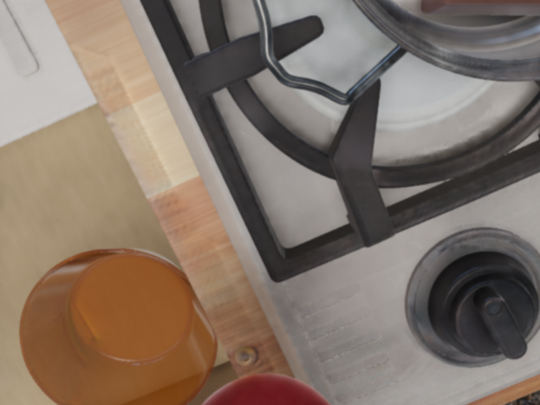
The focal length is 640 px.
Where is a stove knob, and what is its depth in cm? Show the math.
Location: (482, 308)
Opposite edges: (428, 300), (539, 308)
Apparent size = √((539 - 428)² + (308 - 300)²) = 111 px
Real size ≈ 3.5 cm
Distance from the camera = focal length × real size / apparent size = 640 × 3.5 / 111 = 20.2 cm
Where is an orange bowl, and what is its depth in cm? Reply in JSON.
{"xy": [156, 354], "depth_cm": 32.1}
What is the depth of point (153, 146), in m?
0.203
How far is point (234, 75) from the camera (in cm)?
16.9
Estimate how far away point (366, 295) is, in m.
0.210
